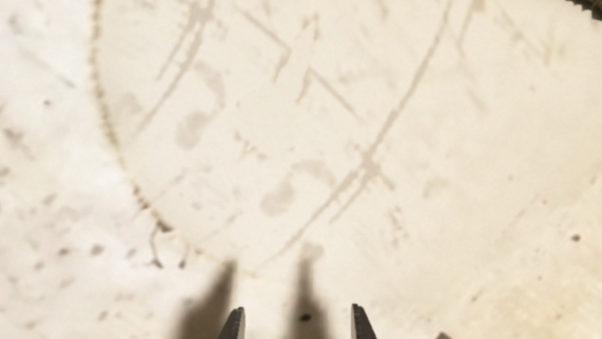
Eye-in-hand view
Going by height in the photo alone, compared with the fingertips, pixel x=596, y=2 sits higher.
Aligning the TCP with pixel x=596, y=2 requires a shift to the right.
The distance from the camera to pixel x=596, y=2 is 16 cm.
